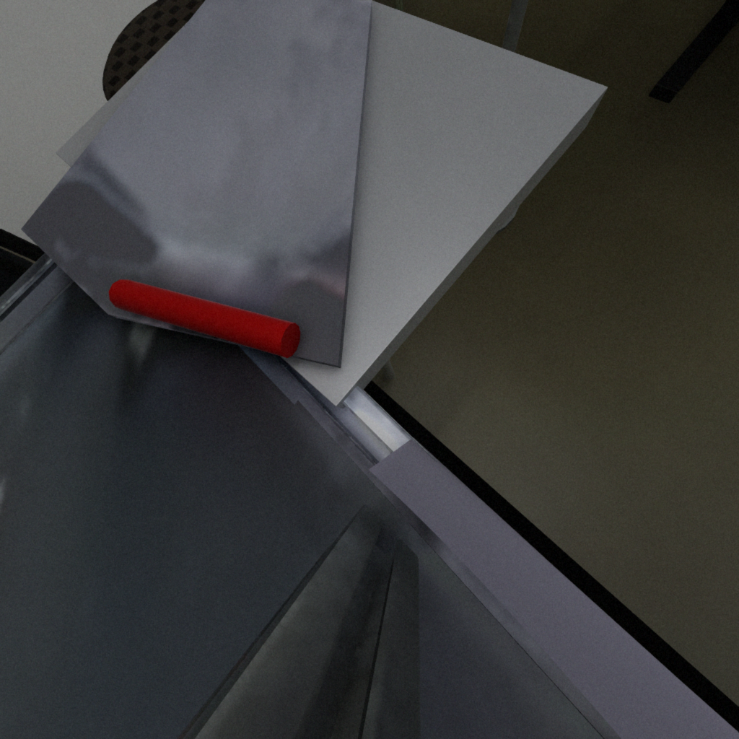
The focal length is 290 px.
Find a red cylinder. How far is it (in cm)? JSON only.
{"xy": [257, 329], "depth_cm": 12.1}
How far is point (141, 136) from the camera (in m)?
0.184
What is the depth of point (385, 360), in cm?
14.7
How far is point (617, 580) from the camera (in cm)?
69.5
